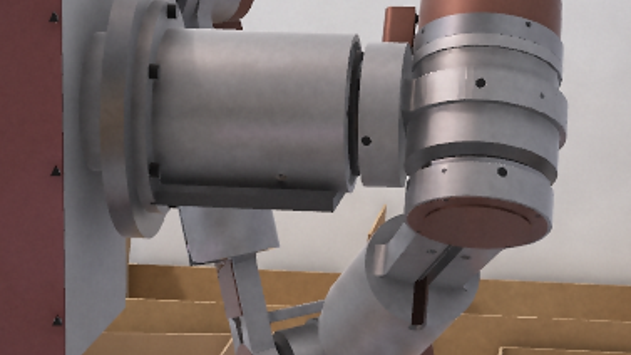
**Question:** Guess how far the spot at pixel [375, 315] is from the lens. No need to be exact.
**Answer:** The spot at pixel [375, 315] sits about 5 feet away.

**Question:** Tell me the distance between the spot at pixel [559, 282] and the spot at pixel [240, 27]. No need to be exact.
**Answer:** Around 2 feet, point to point.

**Question:** need distance the spot at pixel [375, 315] to the spot at pixel [223, 329]
No need to be exact.
**Answer:** Around 2 feet.

**Question:** Determine whether the spot at pixel [240, 27] is located at a distance greater than 3 feet from the camera.
**Answer:** yes

**Question:** Is it the spot at pixel [223, 329] or the spot at pixel [10, 223] that's closer to the camera?
**Answer:** The spot at pixel [10, 223] is nearer the lens.

**Question:** What distance separates the spot at pixel [559, 282] from the camera? No need to be exact.
**Answer:** 7 feet, roughly.

